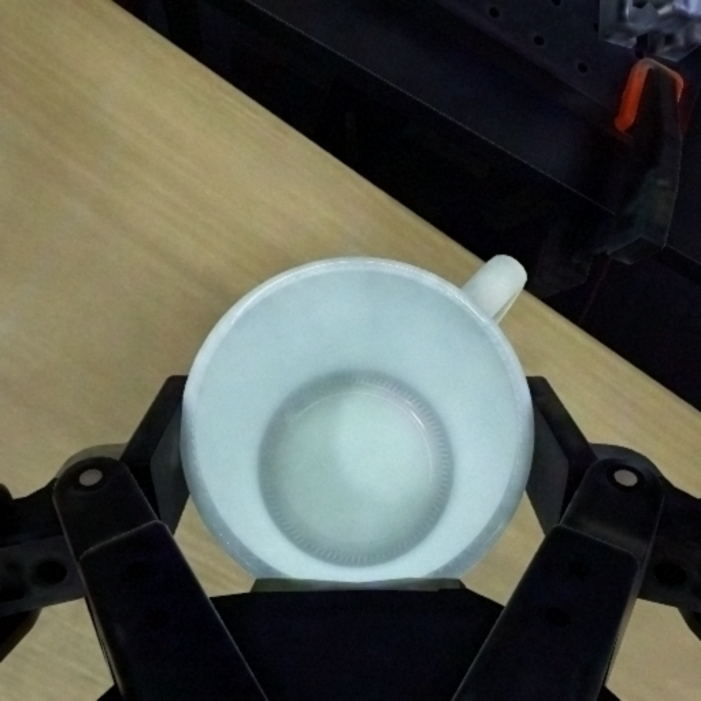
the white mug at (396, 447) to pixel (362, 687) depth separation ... 141 mm
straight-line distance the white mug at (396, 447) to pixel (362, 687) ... 142 mm
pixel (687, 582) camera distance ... 93 mm
